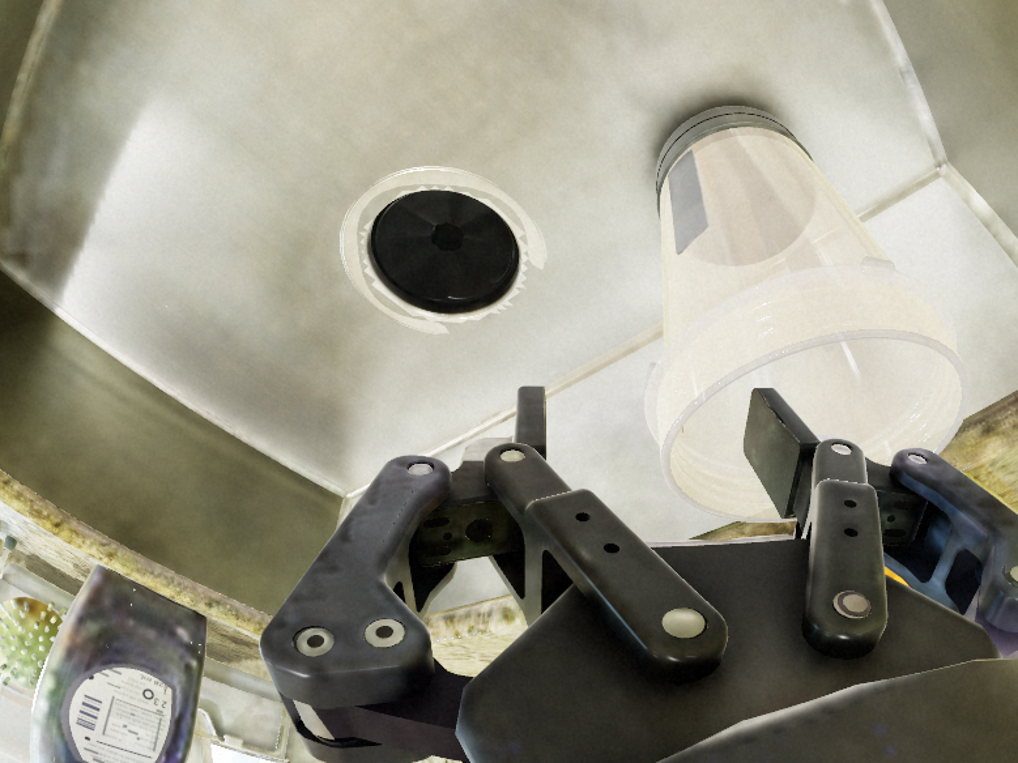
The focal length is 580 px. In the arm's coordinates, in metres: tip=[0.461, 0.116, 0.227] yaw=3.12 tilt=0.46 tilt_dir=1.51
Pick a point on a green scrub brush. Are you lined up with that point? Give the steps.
Green scrub brush: at (24, 639)
Spot straight below the gripper: (615, 170)
Gap right in the image ~ -0.381 m
Gap up in the image ~ -0.193 m
Image right, in the arm's axes = (cos(yaw), sin(yaw)) = (cos(3.12), sin(3.12)) = (-1.000, 0.022)
Image up, in the arm's axes = (-sin(yaw), cos(yaw)) = (-0.022, -1.000)
Move = gap right * image right + gap up * image up = -0.381 * (-1.000, 0.022) + (-0.193) * (-0.022, -1.000) = (0.385, 0.185) m
Goal = tip + move = (0.461, 0.116) + (0.385, 0.185) = (0.846, 0.301) m
Length of the move = sqrt(0.385**2 + 0.185**2) = 0.427 m
Lined up (within 0.02 m)? 0.427 >= 0.02, so no
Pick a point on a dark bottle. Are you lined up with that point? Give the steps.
Dark bottle: at (107, 639)
Spot straight below the gripper: (615, 170)
Gap right in the image ~ -0.311 m
Gap up in the image ~ -0.202 m
Image right, in the arm's axes = (cos(yaw), sin(yaw)) = (cos(3.12), sin(3.12)) = (-1.000, 0.022)
Image up, in the arm's axes = (-sin(yaw), cos(yaw)) = (-0.022, -1.000)
Move = gap right * image right + gap up * image up = -0.311 * (-1.000, 0.022) + (-0.202) * (-0.022, -1.000) = (0.315, 0.195) m
Goal = tip + move = (0.461, 0.116) + (0.315, 0.195) = (0.776, 0.311) m
Length of the move = sqrt(0.315**2 + 0.195**2) = 0.370 m
Lined up (within 0.02 m)? 0.370 >= 0.02, so no
